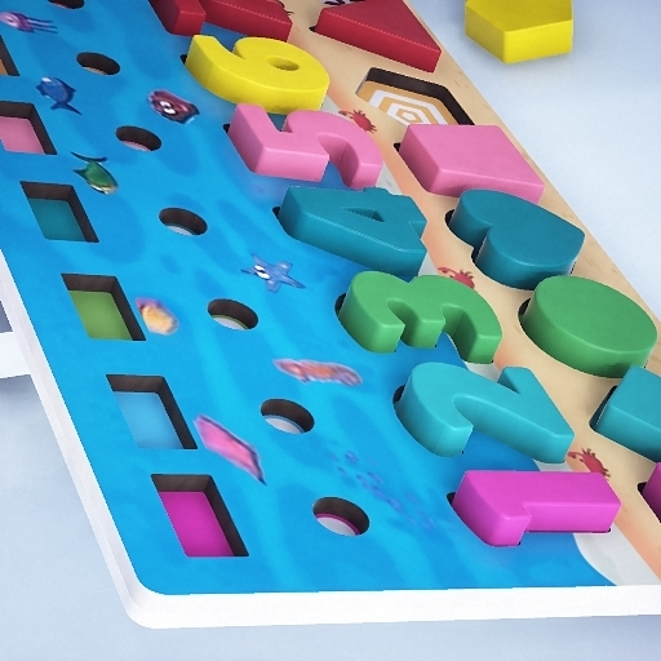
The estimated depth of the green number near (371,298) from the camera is 48.0 centimeters.
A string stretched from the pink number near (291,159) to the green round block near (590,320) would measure 8.9 centimeters.
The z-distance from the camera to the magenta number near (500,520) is 42.6 centimeters.
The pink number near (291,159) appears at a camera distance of 53.0 centimeters.
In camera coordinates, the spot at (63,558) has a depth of 49.1 centimeters.
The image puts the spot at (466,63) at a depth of 64.6 centimeters.
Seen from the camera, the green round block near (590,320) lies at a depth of 50.5 centimeters.
